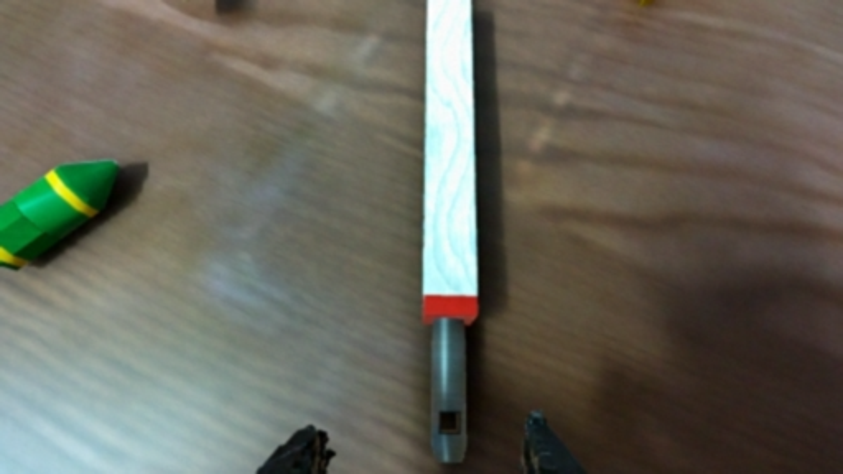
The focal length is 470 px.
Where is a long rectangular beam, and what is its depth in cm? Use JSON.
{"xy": [443, 310], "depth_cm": 13.8}
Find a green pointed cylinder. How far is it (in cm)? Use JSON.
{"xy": [40, 211], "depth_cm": 15.1}
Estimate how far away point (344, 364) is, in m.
0.153
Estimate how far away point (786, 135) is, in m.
0.181
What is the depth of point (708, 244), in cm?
16.7
